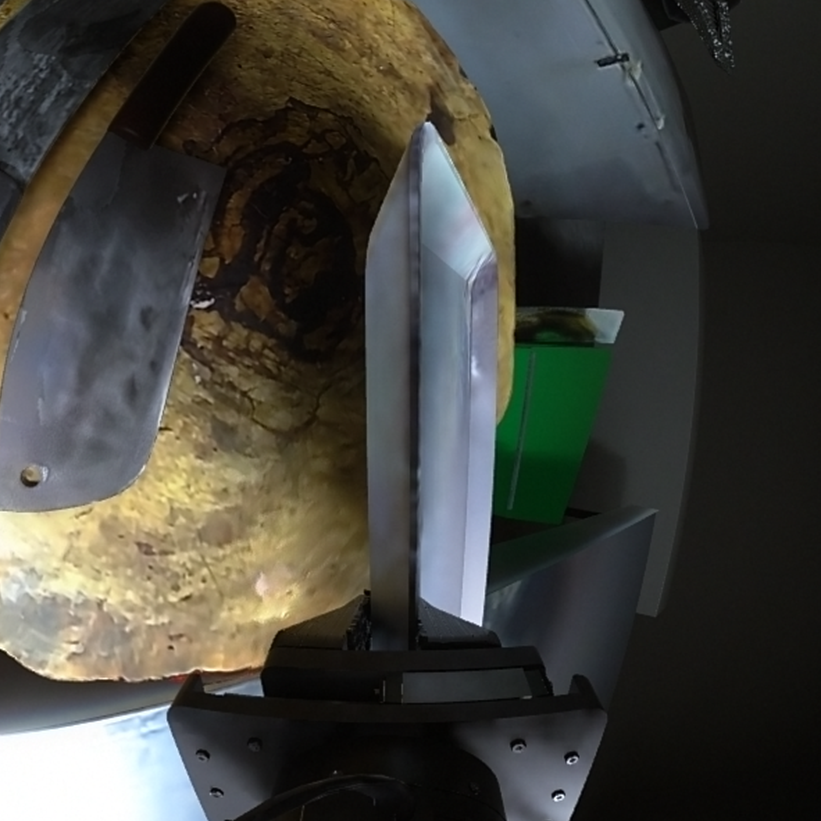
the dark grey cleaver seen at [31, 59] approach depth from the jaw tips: 1.4 cm.
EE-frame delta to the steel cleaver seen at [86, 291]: Left 16.1 cm, up 14.2 cm, forward 5.0 cm.
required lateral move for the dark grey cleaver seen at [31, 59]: Left.
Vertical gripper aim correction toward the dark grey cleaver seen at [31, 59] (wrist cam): Up.
